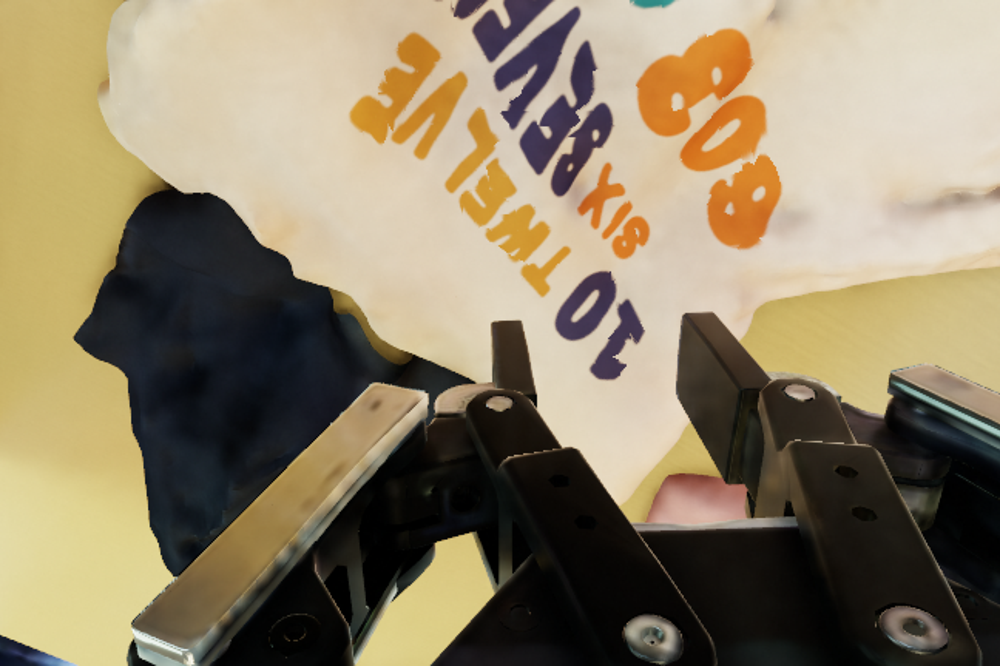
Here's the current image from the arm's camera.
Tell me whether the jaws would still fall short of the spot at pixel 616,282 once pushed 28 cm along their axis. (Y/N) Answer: N.
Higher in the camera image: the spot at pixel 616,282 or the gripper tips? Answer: The spot at pixel 616,282.
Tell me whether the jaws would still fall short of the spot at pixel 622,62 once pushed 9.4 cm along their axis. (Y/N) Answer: Y.
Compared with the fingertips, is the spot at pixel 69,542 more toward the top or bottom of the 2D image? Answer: Bottom.
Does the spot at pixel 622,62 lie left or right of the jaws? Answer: Right.
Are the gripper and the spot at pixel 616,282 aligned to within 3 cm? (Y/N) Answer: N.
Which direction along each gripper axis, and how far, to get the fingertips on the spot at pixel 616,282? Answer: Right 4.1 cm, down 4.3 cm, forward 16.9 cm.
